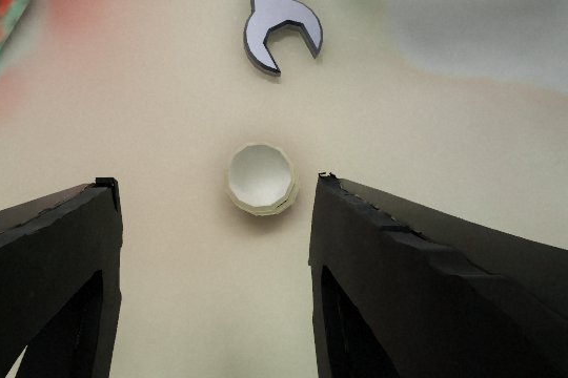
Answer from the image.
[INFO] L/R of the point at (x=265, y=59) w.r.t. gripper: right
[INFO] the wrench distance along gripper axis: 2.8 inches
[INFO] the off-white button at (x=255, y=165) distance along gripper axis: 1.5 inches
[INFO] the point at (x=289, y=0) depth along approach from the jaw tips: 2.9 inches
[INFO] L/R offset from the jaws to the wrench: 0.6 inches right
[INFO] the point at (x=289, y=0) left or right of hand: right
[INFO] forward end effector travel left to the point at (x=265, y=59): 2.5 inches
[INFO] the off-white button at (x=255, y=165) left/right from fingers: 0.3 inches right
